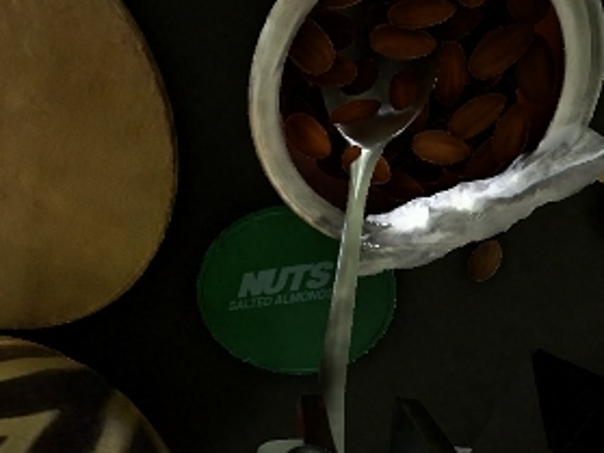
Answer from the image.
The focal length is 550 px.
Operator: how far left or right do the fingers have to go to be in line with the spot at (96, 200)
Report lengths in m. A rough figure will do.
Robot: left: 0.09 metres
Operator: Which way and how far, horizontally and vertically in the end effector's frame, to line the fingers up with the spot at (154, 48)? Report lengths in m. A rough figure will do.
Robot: left: 0.07 metres / up: 0.12 metres
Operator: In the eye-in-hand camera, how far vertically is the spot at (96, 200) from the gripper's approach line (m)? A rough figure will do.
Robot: up: 0.06 metres
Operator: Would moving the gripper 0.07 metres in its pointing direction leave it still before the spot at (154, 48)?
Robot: no
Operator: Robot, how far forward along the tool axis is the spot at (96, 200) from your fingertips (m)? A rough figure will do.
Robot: 0.07 metres
